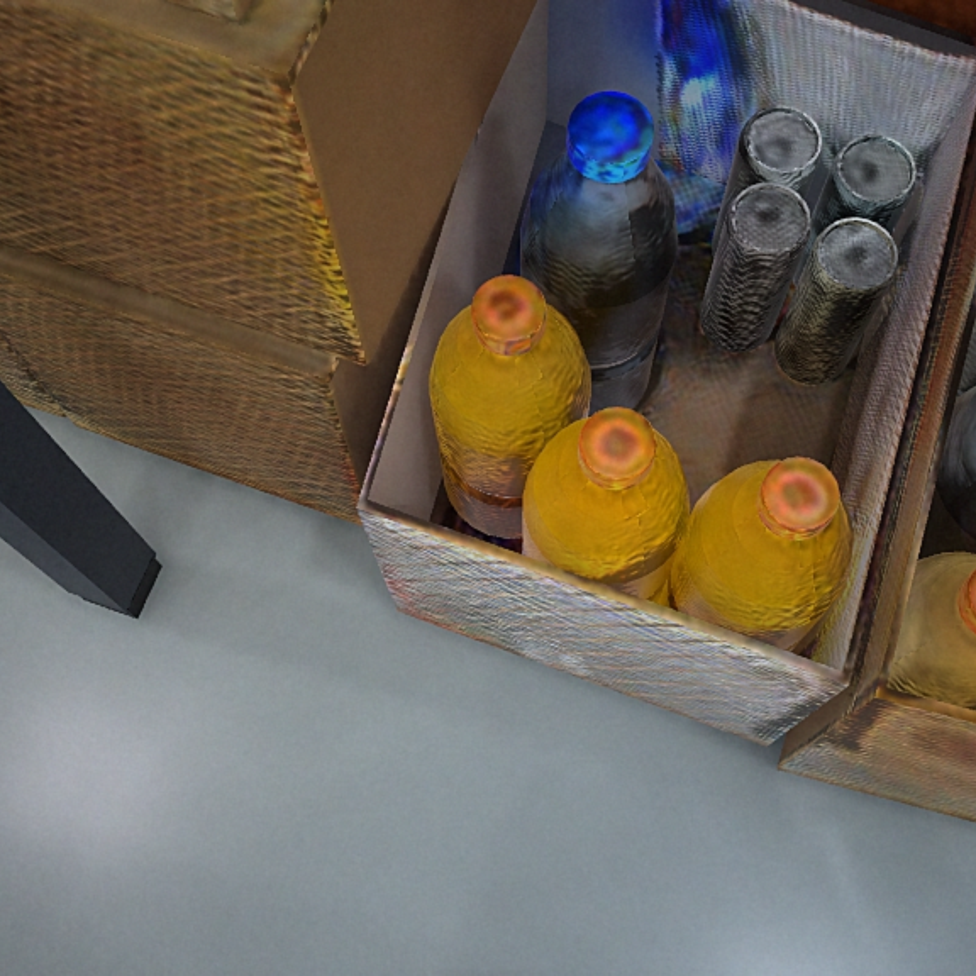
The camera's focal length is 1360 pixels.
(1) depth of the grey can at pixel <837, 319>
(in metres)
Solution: 0.836 metres
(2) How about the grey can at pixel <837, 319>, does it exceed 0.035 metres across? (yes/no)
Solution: yes
